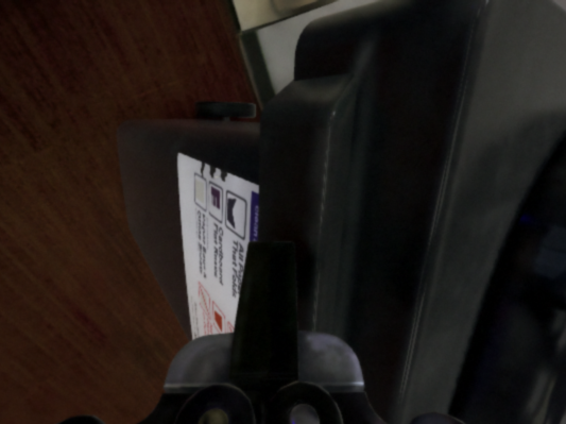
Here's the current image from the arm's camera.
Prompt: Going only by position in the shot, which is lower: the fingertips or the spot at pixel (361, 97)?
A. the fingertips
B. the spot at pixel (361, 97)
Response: A

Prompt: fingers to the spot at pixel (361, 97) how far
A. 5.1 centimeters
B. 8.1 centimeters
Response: A

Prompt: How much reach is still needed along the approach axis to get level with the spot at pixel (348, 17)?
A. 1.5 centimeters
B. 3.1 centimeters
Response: B

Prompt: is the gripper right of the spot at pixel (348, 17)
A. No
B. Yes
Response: A

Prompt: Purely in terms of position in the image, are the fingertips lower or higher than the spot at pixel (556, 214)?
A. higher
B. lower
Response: B

